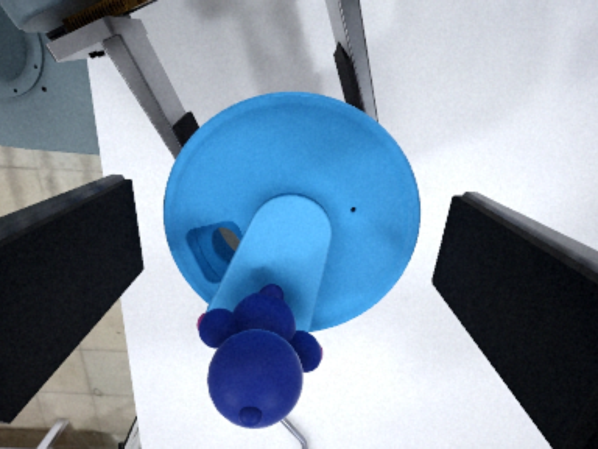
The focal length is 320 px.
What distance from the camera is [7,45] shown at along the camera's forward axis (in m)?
0.70

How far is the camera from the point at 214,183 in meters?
0.09

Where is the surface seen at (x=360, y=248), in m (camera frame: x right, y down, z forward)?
(0.019, 0.008, 0.102)

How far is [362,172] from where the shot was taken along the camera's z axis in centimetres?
9.3

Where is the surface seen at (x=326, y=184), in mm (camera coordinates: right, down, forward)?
(8, -12, 94)

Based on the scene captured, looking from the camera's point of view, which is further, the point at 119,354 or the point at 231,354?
the point at 119,354

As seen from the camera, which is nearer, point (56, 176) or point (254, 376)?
point (254, 376)

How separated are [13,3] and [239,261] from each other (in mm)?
119

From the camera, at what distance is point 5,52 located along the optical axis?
2.288ft

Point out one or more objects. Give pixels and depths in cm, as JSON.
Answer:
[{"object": "light blue lid", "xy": [299, 228], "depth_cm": 9.5}]

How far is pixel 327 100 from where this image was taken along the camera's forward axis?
85 millimetres

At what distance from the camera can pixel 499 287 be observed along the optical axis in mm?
69

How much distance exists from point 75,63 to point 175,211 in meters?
0.94

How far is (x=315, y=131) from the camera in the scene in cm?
8.9

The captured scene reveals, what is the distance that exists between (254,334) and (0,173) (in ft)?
5.40

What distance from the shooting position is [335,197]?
96 millimetres

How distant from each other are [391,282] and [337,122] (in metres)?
0.05

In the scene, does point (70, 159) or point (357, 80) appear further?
point (70, 159)
